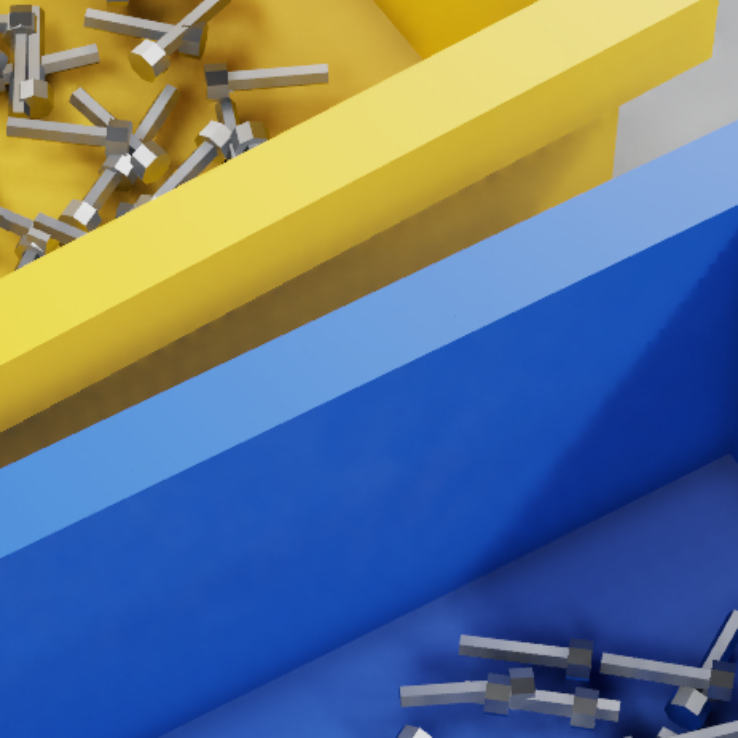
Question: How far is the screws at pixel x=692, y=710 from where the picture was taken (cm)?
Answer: The screws at pixel x=692, y=710 sits about 61.3 centimeters away.

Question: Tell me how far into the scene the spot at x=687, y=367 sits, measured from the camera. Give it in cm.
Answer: Approximately 61.7 centimeters.

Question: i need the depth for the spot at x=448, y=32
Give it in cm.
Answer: 66.5 centimeters, roughly.

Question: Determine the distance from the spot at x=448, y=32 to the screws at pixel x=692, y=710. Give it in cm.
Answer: Roughly 10.8 centimeters.

